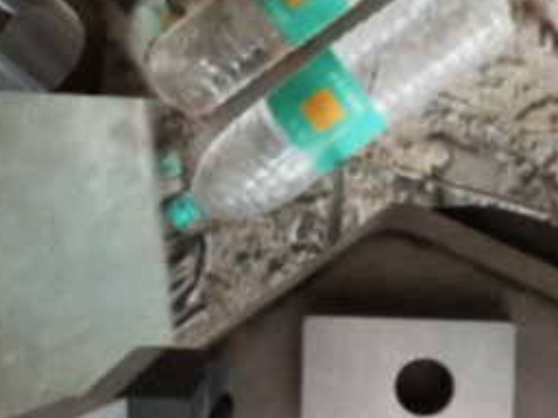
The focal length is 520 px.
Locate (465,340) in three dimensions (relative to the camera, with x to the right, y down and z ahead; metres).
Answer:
(0.033, 0.023, 0.089)

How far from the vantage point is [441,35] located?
0.360m

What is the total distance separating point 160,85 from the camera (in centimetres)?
40.4

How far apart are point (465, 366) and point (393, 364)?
1.3cm

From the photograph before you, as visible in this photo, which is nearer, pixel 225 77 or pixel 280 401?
pixel 280 401

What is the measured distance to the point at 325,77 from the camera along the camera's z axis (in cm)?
36.8

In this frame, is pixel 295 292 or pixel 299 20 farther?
pixel 299 20

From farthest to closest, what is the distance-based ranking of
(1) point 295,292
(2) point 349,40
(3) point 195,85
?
1. (3) point 195,85
2. (2) point 349,40
3. (1) point 295,292

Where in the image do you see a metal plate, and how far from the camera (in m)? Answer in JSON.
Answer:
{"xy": [352, 390], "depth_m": 0.095}

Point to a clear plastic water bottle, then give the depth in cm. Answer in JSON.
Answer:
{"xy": [258, 149], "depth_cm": 39.1}

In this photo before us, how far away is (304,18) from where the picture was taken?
0.388 meters

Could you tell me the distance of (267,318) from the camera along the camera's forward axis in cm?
10.3

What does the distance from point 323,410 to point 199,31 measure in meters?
0.344

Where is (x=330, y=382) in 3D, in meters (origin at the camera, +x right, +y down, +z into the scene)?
(0.010, 0.031, 0.096)

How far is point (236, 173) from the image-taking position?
403mm

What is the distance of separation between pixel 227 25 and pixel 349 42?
0.088 metres

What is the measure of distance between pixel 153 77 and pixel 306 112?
114mm

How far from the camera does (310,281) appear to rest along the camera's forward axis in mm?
101

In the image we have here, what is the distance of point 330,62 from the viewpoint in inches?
14.58
